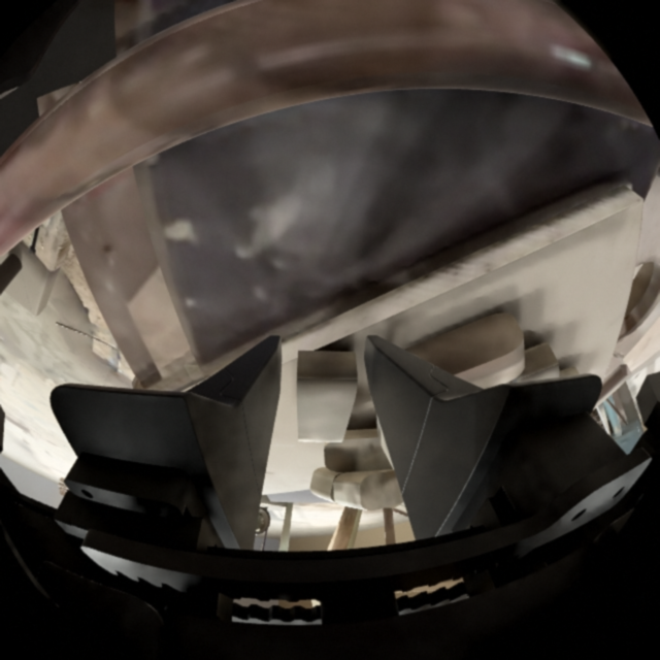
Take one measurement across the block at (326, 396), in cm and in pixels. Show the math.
True size ≈ 2.3 cm
Edges: (297, 396), (355, 396)
Size in the image = 355 − 297 = 58 px
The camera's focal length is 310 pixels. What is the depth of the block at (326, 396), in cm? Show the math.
Distance from the camera = focal length × true size ÷ size in the image = 310 × 2.3 ÷ 58 = 12.3 cm
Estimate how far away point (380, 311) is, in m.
0.12
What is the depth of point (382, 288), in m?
0.12
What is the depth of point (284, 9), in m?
0.03
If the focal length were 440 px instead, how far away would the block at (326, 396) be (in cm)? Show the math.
Distance from the camera = focal length × true size ÷ size in the image = 440 × 2.3 ÷ 58 = 17.4 cm
